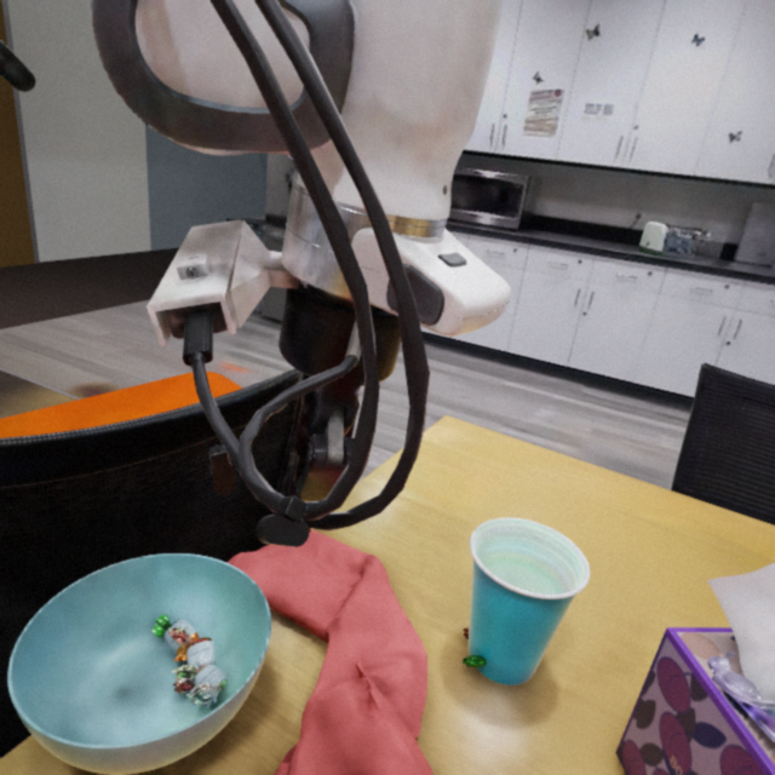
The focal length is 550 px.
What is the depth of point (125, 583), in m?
0.459
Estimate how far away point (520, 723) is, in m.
0.434
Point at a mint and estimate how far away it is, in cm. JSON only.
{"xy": [202, 652], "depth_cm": 44.2}
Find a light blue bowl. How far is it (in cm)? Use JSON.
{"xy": [102, 621], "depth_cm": 44.6}
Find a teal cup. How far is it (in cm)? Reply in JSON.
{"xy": [543, 574], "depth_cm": 49.0}
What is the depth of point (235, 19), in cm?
12.7
